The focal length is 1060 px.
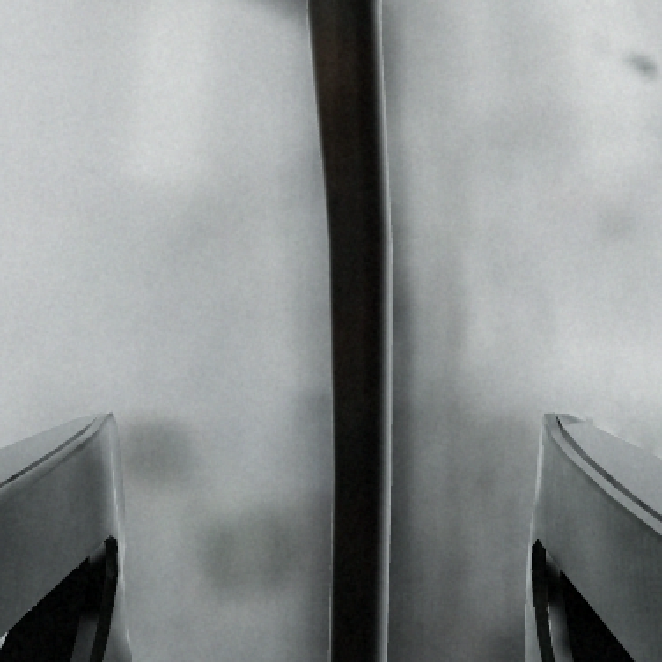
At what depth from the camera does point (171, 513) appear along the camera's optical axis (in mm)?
127

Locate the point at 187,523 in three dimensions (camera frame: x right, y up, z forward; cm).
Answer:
(-1.7, -2.2, 12.7)

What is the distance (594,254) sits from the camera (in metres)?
0.128

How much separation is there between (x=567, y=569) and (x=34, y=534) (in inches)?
1.50

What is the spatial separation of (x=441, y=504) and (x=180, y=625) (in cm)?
3.3

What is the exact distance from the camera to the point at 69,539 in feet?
0.268

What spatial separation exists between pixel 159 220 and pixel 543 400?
0.051 meters

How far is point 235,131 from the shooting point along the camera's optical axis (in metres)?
0.130

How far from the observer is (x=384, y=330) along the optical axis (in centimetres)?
11.2

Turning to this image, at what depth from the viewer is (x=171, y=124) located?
0.131 m

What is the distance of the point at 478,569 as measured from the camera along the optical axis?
0.126m

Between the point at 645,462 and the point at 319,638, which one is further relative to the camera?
the point at 319,638

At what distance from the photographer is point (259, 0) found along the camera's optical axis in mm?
131

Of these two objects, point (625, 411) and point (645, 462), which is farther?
point (625, 411)

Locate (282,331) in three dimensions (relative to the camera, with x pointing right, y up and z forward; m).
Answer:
(-0.006, 0.000, 0.128)

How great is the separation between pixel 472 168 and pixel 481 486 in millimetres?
38

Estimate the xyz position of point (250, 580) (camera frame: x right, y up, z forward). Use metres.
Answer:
(-0.009, -0.028, 0.127)

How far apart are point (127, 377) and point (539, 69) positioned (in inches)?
2.49

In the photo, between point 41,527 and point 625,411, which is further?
point 625,411

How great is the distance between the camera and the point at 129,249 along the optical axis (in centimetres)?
13.0
